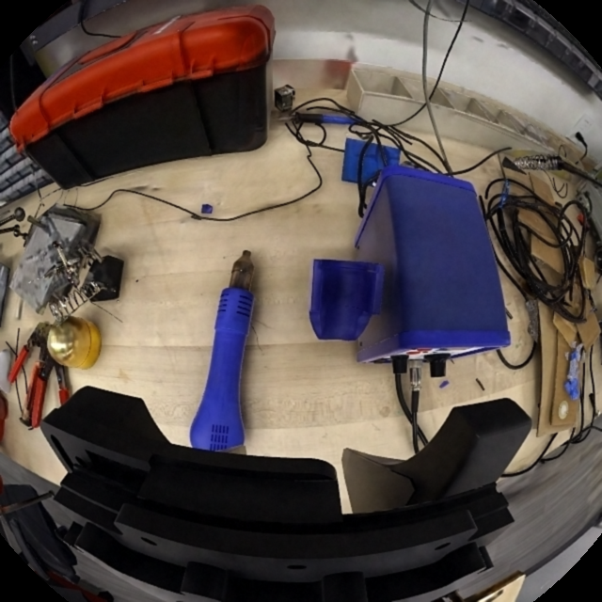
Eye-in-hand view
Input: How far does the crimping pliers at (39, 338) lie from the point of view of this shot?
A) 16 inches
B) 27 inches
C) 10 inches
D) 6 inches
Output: C)
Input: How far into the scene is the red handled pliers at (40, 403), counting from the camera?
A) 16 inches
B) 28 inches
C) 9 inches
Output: C)
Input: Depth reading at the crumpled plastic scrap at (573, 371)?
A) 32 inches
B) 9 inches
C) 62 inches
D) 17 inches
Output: B)
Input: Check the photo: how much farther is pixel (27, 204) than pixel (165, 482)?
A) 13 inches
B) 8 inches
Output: A)
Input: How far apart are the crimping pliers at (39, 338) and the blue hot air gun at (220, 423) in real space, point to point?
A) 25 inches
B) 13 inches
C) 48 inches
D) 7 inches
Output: B)
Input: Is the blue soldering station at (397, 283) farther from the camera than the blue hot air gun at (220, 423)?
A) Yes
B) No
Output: B)
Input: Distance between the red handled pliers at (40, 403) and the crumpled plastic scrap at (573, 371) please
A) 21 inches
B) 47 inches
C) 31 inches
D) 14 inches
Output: C)
